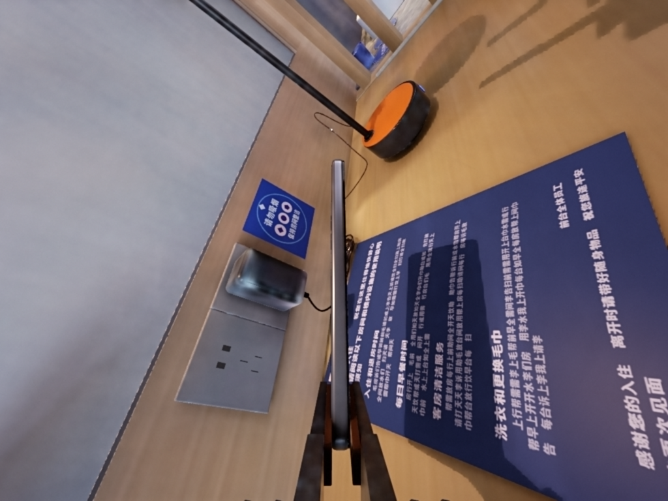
Does the charger plug at (x=287, y=282) measure wider than 2.7 centimetres across?
=> Yes
From where this photo was taken, how far away is the desk lamp at (x=408, y=111)?
=> 33.8 centimetres
What would the charger plug at (x=287, y=282) measure tip to tip?
=> 9.2 centimetres
Estimate depth: the charger plug at (x=287, y=282).
=> 28.2 centimetres
